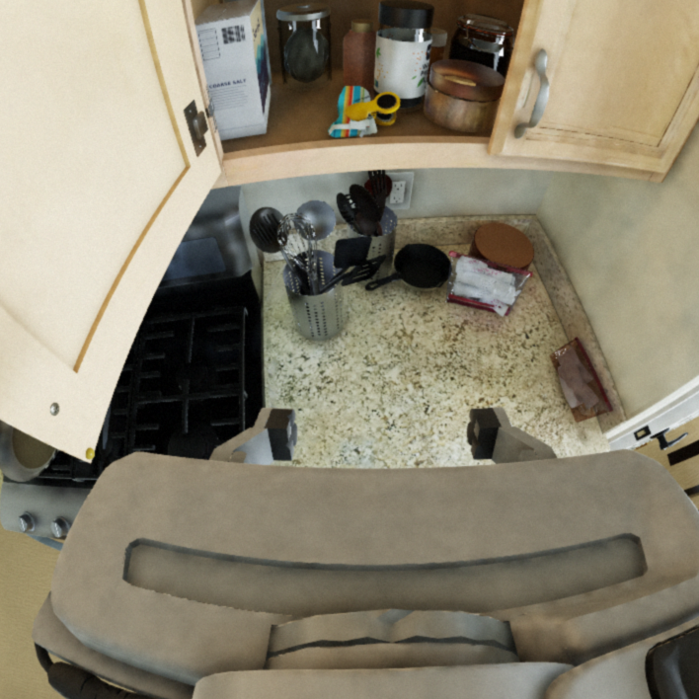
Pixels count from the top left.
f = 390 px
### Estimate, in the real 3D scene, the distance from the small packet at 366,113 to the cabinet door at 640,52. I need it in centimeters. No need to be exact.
37

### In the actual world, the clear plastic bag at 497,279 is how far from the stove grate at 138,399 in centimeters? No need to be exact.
86

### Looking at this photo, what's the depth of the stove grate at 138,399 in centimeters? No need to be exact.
77

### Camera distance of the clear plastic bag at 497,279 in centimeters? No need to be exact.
85

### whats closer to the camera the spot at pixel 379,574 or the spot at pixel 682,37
spot at pixel 379,574

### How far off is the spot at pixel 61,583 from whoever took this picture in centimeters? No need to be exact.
7

